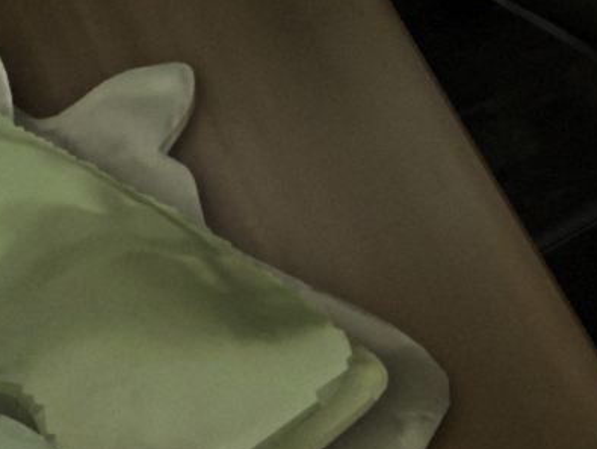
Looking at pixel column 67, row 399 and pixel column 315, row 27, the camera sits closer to pixel column 67, row 399.
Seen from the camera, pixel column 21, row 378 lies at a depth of 65.9 centimetres.
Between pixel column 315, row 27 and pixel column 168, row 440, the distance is 21.3 centimetres.
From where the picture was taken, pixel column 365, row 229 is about 75.4 centimetres away.
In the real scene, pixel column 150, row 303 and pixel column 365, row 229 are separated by 10.3 centimetres, point to point.
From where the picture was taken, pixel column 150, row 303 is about 68.1 centimetres away.
